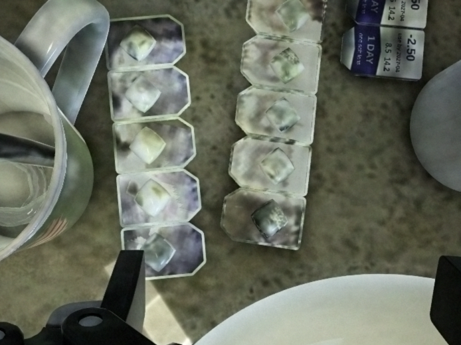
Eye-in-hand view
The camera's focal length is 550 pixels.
The remaining forward travel before the fingers are even with the spot at (120, 158) is 13.1 cm.
The remaining forward travel before the fingers are even with the spot at (426, 39) is 15.4 cm.
The remaining forward travel before the fingers are even with the spot at (60, 62) is 15.1 cm.
In the left-right direction, the spot at (120, 158) is displaced from the claw by 6.9 cm left.
The spot at (60, 62) is positioned to the gripper's left.
Measured sideways from the fingers, the position of the spot at (426, 39) is 10.0 cm right.
